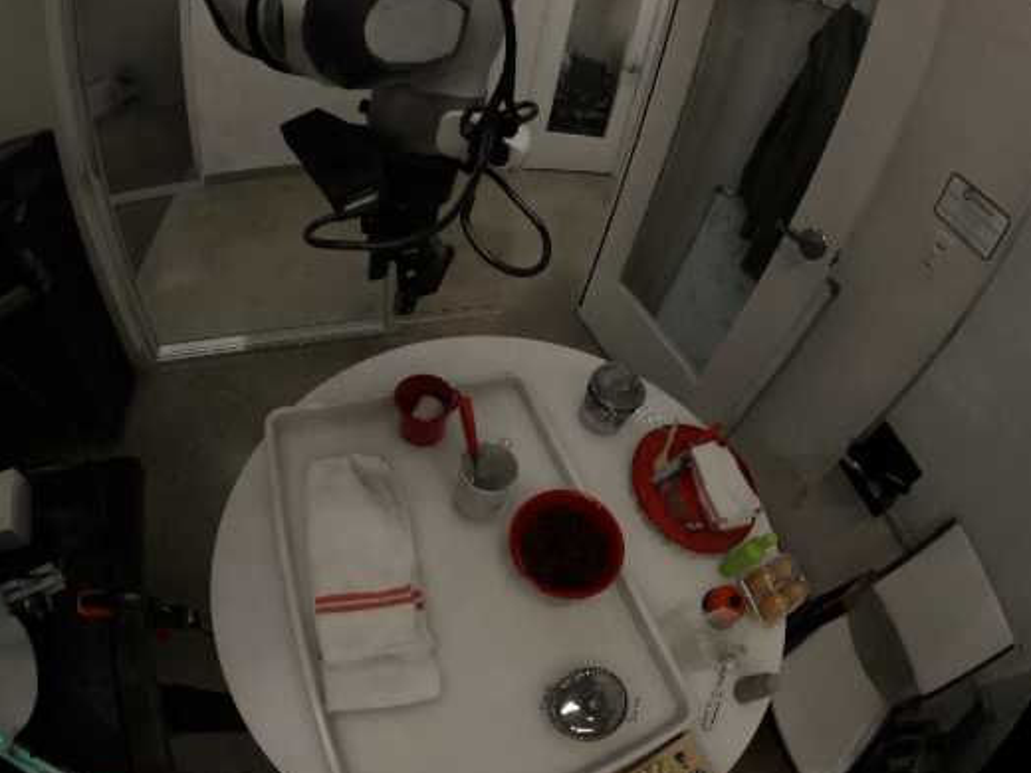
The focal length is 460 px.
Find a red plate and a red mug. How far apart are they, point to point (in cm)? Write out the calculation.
Red plate: pixel (655, 508), depth ≈ 65.3 cm
Red mug: pixel (425, 385), depth ≈ 71.0 cm
Difference across the image ≈ 41.3 cm
Depth difference = 71.0 - 65.3 = 5.7 cm
Distance = √(difference across the image² + depth difference²) = √(41.3² + 5.7²) = 41.7 cm
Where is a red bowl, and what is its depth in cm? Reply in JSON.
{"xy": [528, 510], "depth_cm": 59.2}
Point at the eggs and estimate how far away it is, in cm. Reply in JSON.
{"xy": [768, 591], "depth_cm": 50.5}
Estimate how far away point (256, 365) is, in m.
1.691
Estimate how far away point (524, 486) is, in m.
0.672
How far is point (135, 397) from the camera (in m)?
1.464
